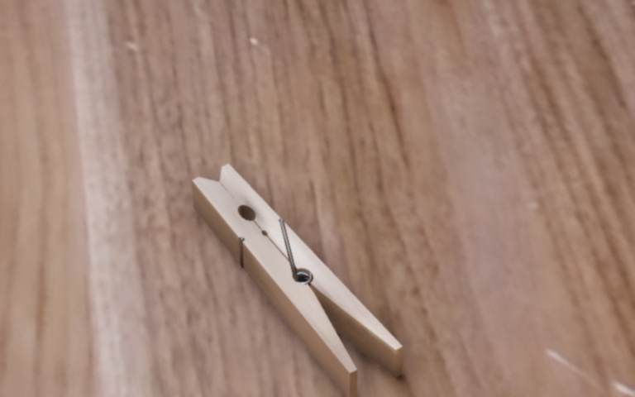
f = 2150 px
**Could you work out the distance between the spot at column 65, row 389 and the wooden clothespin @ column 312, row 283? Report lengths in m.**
0.061 metres

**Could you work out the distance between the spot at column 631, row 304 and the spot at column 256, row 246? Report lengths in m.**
0.088 metres

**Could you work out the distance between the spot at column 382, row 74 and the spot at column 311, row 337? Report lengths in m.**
0.096 metres

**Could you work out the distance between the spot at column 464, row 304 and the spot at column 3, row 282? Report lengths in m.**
0.109 metres

